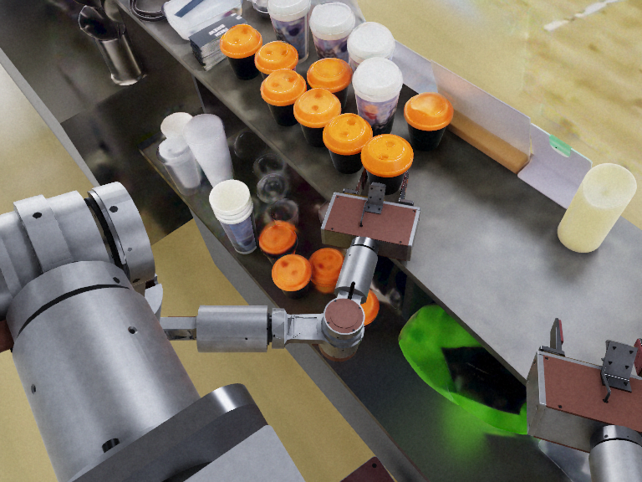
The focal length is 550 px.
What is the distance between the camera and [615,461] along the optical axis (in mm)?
471

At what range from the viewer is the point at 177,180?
1.41 meters

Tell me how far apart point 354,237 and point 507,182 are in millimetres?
325

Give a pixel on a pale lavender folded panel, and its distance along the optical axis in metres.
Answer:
(559, 184), 0.994 metres

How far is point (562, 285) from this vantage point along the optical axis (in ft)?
2.92

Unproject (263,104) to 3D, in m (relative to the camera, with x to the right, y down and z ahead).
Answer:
(-0.121, -0.289, 1.160)

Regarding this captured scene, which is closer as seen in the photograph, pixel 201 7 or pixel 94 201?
pixel 94 201

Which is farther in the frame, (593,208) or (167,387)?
(593,208)

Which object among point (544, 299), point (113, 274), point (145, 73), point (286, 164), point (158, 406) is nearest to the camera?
point (158, 406)

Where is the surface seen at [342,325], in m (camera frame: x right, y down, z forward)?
(0.032, 0.124, 0.813)

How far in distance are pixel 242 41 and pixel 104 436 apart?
37.85 inches

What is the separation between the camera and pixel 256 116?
3.746ft

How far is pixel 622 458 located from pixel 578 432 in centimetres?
5.4

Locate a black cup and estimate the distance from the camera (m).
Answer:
(425, 136), 1.015 m

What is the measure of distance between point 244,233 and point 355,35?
0.50 m

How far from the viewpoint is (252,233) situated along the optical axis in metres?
1.30

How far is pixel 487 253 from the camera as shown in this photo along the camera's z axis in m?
0.93

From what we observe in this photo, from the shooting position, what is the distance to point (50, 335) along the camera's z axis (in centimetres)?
37.0

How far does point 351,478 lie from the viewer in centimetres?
145.8
